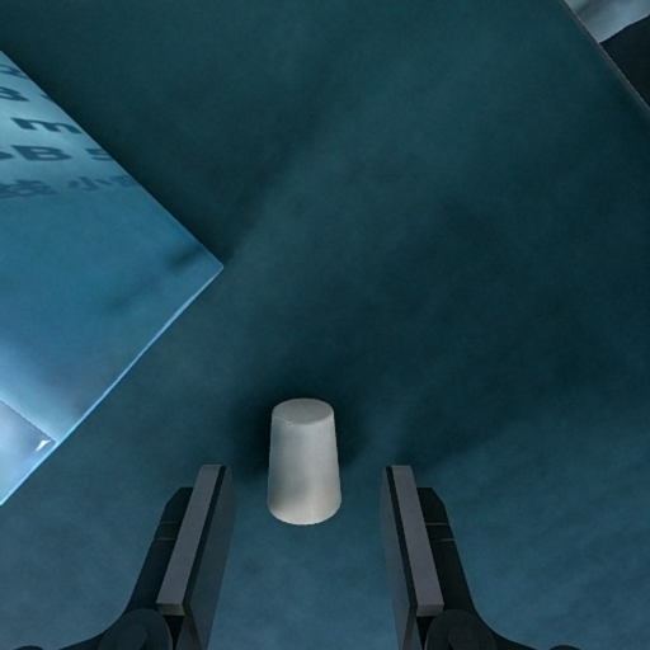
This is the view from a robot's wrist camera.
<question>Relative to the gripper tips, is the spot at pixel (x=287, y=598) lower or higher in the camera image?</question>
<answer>lower</answer>
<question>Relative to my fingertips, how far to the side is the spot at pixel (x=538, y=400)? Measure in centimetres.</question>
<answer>right 6 cm</answer>
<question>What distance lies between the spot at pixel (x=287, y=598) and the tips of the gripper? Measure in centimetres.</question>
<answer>roughly 6 cm</answer>
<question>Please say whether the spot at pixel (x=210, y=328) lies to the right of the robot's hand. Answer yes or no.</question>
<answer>no</answer>
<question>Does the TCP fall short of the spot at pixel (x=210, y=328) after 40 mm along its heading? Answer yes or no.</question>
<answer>no</answer>
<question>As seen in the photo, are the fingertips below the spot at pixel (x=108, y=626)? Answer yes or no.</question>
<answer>no</answer>
